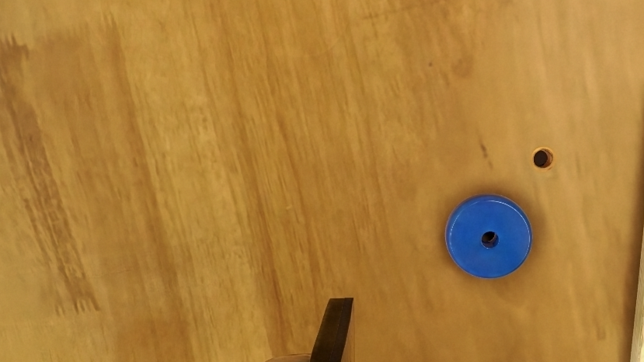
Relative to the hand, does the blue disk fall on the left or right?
Right
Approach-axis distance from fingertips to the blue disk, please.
About 7.7 cm
